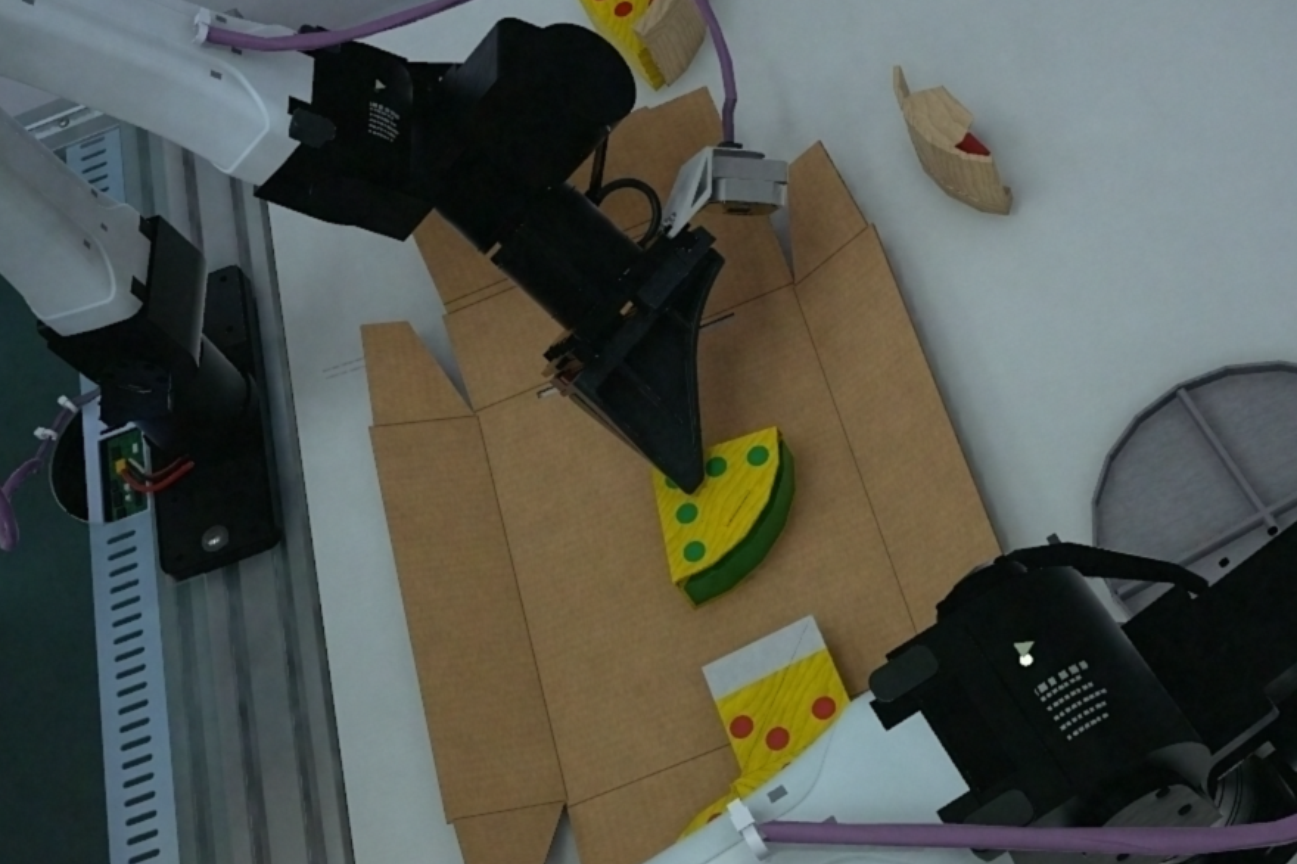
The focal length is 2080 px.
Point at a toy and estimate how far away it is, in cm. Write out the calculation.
Pixel: (712, 524)
Endpoints: (710, 446), (751, 573)
Apparent size = sqrt((751 - 710)^2 + (573 - 446)^2) = 133 px
Physical size ≈ 6.9 cm
Depth = focal length * physical size / apparent size = 2080 * 6.9 / 133 = 107.9 cm
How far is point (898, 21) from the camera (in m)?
1.243
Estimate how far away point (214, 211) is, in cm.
130.9
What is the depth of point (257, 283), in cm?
126.9
